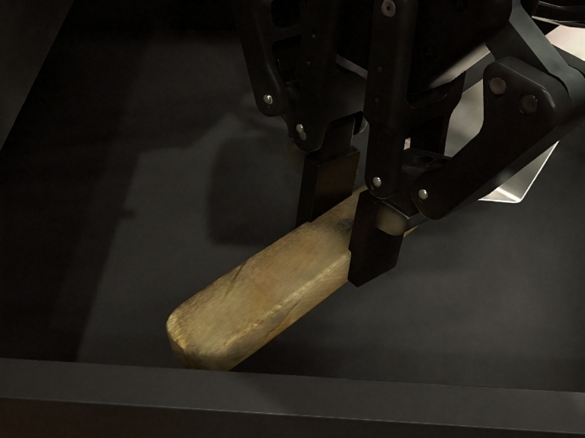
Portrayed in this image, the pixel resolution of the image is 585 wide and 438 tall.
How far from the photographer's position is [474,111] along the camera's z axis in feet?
1.085

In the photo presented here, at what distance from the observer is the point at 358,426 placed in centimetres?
19.9

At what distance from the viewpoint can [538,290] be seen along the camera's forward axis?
1.032ft

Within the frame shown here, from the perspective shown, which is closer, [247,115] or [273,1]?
[273,1]

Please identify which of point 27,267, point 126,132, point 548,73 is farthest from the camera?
point 126,132

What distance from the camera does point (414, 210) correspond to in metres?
0.247

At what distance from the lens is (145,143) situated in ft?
1.253

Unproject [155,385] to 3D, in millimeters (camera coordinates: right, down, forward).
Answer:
(-36, 44, 205)

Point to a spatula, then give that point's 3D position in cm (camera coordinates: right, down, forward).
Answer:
(227, 325), at (-2.1, 3.4, 24.9)

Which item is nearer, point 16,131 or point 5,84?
point 5,84

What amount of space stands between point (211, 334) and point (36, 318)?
10.2 centimetres

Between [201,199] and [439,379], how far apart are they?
13.4 cm

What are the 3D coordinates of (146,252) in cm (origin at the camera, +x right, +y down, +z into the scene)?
(-6.2, 1.4, 33.5)

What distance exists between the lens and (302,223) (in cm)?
28.5

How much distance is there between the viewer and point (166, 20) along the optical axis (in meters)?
0.442

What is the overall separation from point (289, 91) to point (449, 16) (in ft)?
0.253

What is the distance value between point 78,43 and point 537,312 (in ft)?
0.942

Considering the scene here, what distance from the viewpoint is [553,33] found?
0.345m
